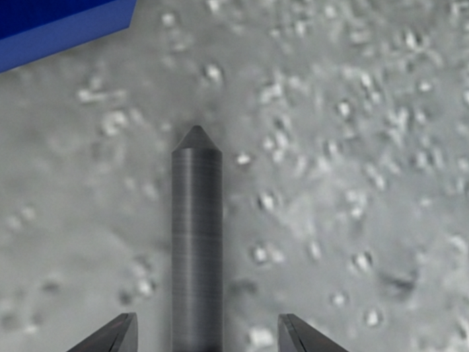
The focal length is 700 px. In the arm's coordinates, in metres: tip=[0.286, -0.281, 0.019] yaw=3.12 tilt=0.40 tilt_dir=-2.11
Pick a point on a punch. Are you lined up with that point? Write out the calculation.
Punch: at (199, 349)
Where the gripper would land: (181, 317)
Offset right in the picture ≈ 0.003 m
Offset up in the picture ≈ -0.007 m
Picture right, in the arm's axes = (cos(yaw), sin(yaw)) = (cos(3.12), sin(3.12)) = (-1.000, 0.022)
Picture up, in the arm's axes = (-sin(yaw), cos(yaw)) = (-0.022, -1.000)
Move = offset right × picture right + offset up × picture up = 0.003 × (-1.000, 0.022) + (-0.007) × (-0.022, -1.000) = (-0.003, 0.007) m
New position = tip + move = (0.286, -0.281) + (-0.003, 0.007) = (0.283, -0.274) m
Distance to move = √((-0.003)² + 0.007²) = 0.008 m
Lined up (within 0.02 m)? 0.008 < 0.02, so yes
